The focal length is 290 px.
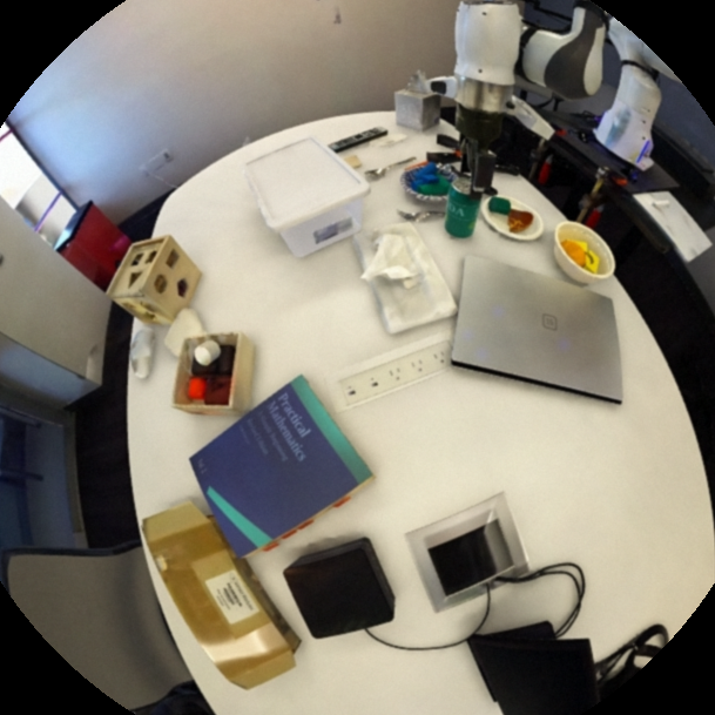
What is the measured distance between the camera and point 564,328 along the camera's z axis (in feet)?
1.408

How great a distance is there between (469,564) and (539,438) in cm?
22.2

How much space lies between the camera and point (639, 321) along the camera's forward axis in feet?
1.402

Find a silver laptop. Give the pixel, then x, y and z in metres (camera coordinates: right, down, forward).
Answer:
[537,334], at (0.306, -0.039, 0.431)

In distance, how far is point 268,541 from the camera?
0.337 metres

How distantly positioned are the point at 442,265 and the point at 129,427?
0.729m

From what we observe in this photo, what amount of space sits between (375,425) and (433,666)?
17.07 inches

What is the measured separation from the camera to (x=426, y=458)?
1.325 feet

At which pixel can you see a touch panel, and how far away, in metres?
[490, 655], 0.214 metres

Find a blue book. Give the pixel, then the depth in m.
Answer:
[312,465], 0.377 m

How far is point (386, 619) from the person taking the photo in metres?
0.264

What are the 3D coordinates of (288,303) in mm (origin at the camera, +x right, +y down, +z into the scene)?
(-131, -102, 535)

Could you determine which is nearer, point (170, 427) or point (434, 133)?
point (170, 427)

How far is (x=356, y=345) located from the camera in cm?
48.5

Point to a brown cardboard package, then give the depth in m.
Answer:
(218,577), 0.307 m

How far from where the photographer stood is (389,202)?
0.612 metres

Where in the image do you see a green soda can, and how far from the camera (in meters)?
(460, 223), 0.502 meters

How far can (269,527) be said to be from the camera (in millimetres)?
345

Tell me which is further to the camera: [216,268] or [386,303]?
[216,268]

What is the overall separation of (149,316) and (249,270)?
25.6 cm

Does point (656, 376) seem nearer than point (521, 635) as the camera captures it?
No

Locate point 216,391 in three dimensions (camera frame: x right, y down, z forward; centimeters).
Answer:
(-23.6, 5.7, 44.8)
